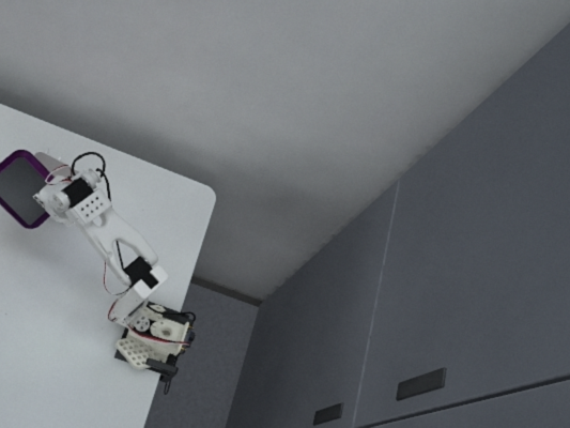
- the point at (301, 367) depth (from camera): 127.8 centimeters
- straight-line distance the point at (301, 367) to the point at (2, 235): 60.6 centimeters
- distance to the point at (259, 247) minus distance to the point at (19, 76): 39.4 centimeters
- the point at (2, 235) observed depth: 107.8 centimeters
